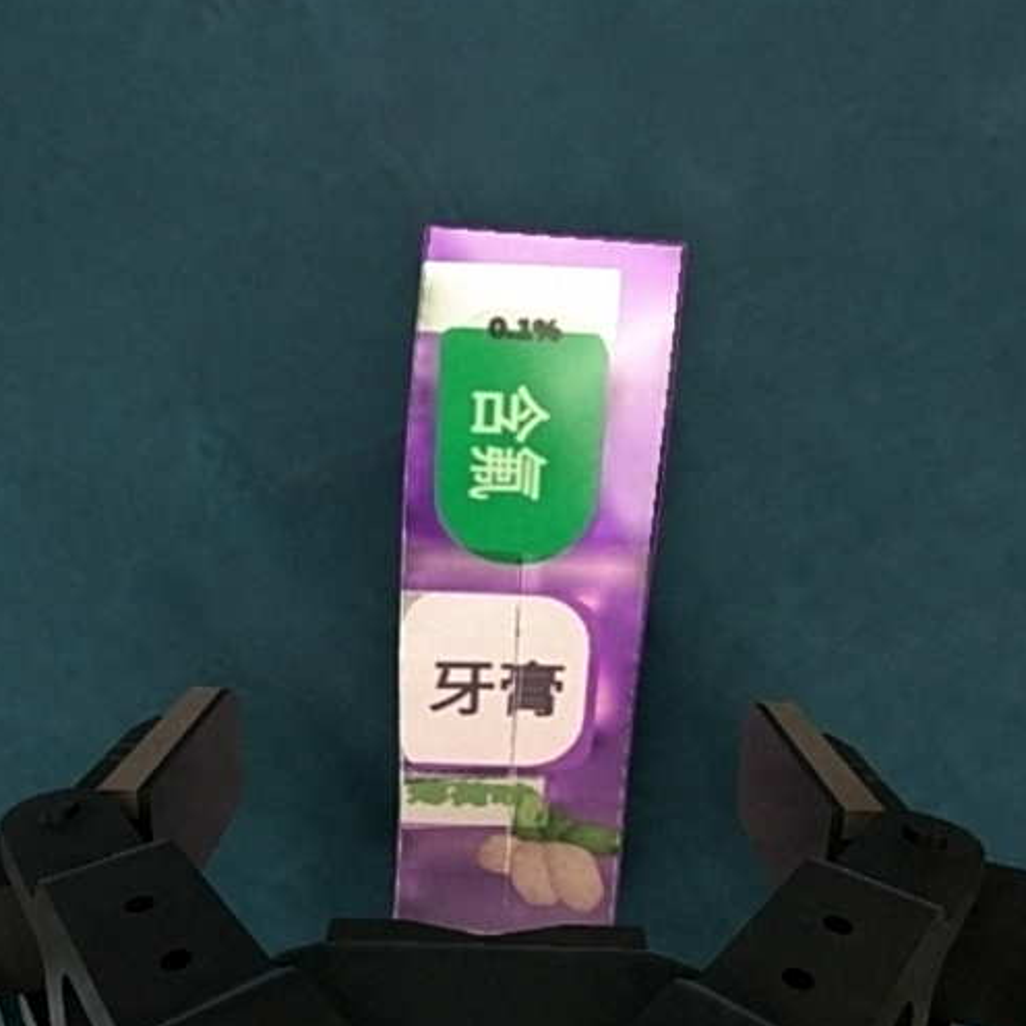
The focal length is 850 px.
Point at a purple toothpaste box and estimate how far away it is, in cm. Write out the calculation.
Position in the image: (483, 522)
Edge pixels: (401, 570), (649, 594)
Size in the image = sqrt((649 - 401)**2 + (594 - 570)**2) = 249 px
Physical size ~ 5.4 cm
Distance from the camera = focal length * physical size / size in the image = 850 * 5.4 / 249 = 18.4 cm
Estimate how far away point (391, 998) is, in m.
0.073
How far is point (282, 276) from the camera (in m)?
0.212
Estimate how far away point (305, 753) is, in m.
0.241
